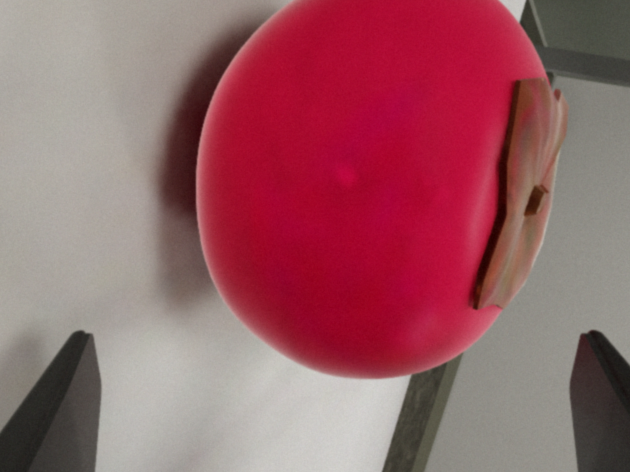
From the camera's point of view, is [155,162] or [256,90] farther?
[155,162]

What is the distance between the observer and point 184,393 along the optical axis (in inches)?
6.95

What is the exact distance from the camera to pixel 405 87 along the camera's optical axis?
117mm

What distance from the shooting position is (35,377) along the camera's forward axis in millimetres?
134

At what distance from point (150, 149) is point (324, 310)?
47 mm

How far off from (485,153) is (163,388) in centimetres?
9.0

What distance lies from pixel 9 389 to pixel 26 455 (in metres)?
0.041

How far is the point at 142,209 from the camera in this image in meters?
0.147

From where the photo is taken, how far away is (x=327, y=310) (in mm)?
126

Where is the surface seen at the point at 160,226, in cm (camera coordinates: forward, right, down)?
(15.3, -3.1, -0.2)

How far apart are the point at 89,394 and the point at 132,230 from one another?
4.1cm

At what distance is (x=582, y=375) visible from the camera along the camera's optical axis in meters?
0.116

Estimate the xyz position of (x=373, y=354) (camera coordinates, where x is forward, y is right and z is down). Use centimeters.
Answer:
(13.3, 1.0, 2.1)

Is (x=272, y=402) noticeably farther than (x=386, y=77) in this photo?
Yes

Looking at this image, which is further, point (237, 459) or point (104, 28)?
point (237, 459)

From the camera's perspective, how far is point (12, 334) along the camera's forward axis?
0.127m

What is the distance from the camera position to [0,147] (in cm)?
11.5

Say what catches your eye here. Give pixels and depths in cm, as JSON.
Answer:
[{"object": "red persimmon", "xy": [322, 236], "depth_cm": 12.0}]
